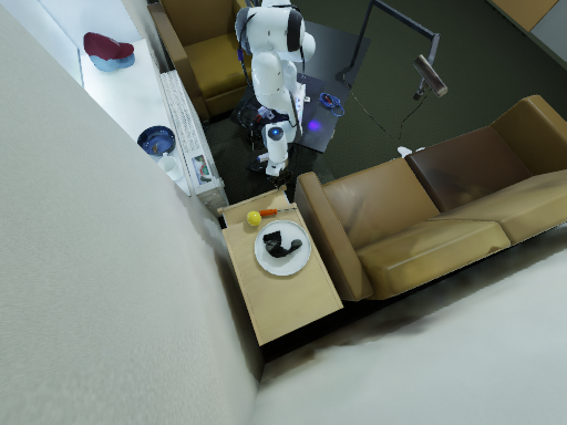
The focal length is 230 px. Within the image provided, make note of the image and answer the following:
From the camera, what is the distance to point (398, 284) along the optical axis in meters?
0.910

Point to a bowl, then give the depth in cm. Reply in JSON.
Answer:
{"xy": [147, 138], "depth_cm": 121.5}

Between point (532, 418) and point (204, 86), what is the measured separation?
2.275 metres

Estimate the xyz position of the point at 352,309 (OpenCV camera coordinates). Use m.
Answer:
(0.514, 0.720, 1.683)

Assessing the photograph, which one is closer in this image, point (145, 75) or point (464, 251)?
point (464, 251)

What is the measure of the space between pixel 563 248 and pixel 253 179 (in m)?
1.978

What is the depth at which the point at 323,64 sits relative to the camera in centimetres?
150.0

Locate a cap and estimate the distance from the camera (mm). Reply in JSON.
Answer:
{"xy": [121, 62], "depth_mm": 1420}

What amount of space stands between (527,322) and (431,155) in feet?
4.013

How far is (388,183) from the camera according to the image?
1515 mm

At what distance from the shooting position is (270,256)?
1067 millimetres

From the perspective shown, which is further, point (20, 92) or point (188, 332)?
point (188, 332)

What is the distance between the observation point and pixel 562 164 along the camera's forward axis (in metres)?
1.420

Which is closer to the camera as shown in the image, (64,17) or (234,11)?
(64,17)

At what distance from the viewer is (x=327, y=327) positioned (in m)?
1.640

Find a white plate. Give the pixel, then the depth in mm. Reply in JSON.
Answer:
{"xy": [292, 262], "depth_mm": 1056}

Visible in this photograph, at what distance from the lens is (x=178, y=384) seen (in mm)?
471

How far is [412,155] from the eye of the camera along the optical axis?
1.604m

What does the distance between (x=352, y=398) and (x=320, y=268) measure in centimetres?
48.7

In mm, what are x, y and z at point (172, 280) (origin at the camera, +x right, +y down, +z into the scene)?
(-304, 186, 619)
